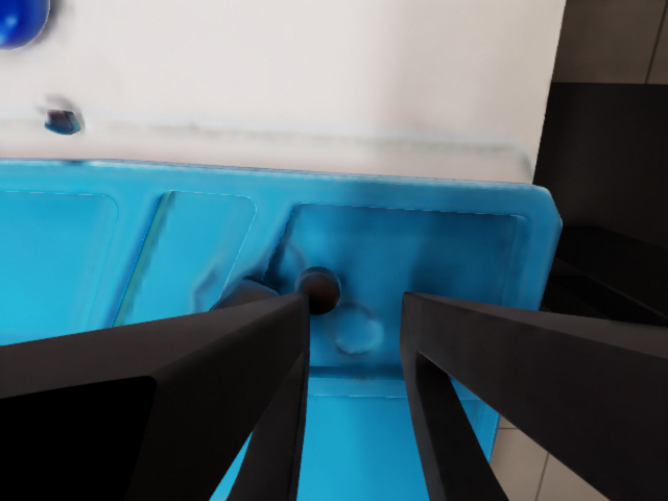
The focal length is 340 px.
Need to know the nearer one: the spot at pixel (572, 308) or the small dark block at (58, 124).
I'd say the small dark block at (58, 124).
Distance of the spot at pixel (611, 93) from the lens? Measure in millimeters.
545 millimeters, roughly.
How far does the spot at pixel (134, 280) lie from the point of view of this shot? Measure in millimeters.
Around 76 millimeters.
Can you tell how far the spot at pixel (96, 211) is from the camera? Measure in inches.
Depth: 2.9 inches.
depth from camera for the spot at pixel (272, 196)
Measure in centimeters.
Looks like 6.8 centimeters.
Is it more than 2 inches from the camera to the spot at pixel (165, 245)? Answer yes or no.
yes
